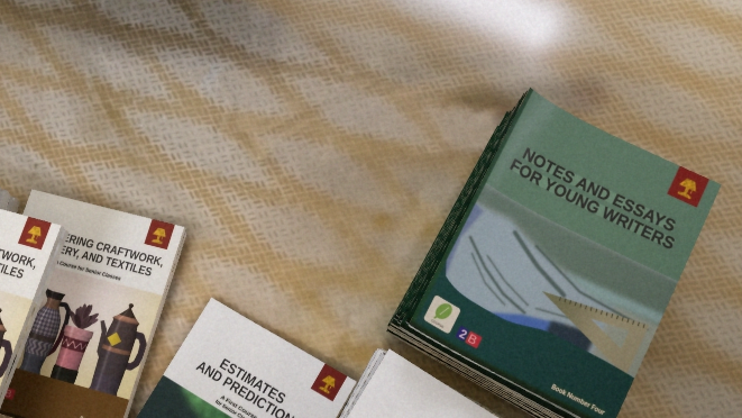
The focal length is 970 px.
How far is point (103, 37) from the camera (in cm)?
134.8
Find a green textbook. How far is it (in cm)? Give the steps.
Position in the image: (570, 321)
Opposite edges: (507, 380), (627, 142)
Size in pixels = sqrt((627 - 507)^2 + (380 - 142)^2) = 267 px
Real size: about 27.1 cm
Depth = focal length * real size / size in pixels = 970 * 27.1 / 267 = 98.5 cm
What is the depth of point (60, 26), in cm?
136.0
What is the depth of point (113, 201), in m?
1.276
